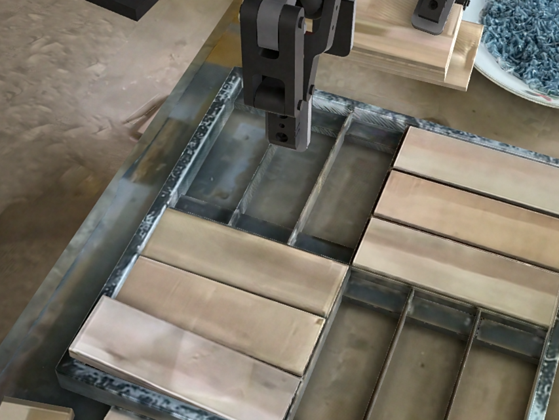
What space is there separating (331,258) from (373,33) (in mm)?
164

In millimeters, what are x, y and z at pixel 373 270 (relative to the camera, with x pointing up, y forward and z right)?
(-44, 686, 67)

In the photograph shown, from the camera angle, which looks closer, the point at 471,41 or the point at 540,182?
the point at 471,41

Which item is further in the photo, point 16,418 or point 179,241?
point 179,241

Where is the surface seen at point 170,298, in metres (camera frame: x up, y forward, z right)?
(-0.062, 0.670, -0.076)

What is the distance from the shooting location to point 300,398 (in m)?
0.638

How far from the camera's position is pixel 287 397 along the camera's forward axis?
2.044 feet

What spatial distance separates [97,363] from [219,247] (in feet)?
0.411

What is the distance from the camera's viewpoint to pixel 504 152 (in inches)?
29.86

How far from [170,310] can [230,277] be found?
50 millimetres

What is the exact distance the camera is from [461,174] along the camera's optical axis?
741mm

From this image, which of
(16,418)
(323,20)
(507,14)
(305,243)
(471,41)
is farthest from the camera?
(507,14)

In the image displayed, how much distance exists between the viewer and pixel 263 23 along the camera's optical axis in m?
0.391

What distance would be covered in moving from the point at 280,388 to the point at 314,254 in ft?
0.364

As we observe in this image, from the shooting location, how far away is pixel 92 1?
89.4 cm

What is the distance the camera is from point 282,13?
388 mm

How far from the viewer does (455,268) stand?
0.686 m

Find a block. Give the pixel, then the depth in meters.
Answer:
(504, 226), 0.709 meters
